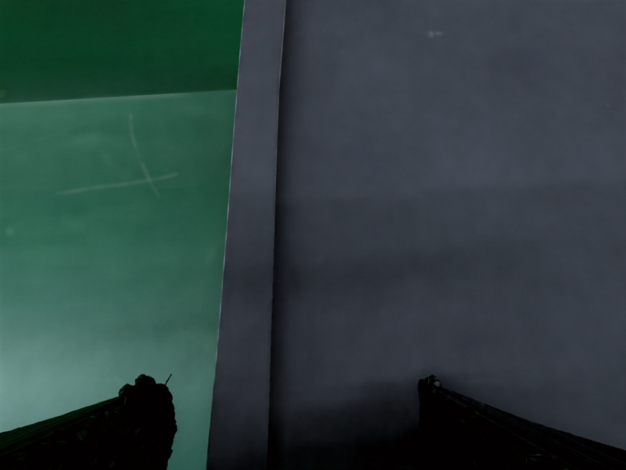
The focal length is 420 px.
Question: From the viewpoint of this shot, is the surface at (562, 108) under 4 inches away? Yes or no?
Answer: no

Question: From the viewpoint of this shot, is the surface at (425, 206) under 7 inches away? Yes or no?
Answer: yes

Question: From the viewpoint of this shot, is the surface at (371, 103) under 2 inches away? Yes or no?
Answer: no

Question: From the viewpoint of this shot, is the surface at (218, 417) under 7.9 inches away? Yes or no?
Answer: yes

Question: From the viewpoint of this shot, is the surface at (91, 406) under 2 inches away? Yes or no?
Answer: no

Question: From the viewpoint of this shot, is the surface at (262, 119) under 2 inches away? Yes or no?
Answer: no

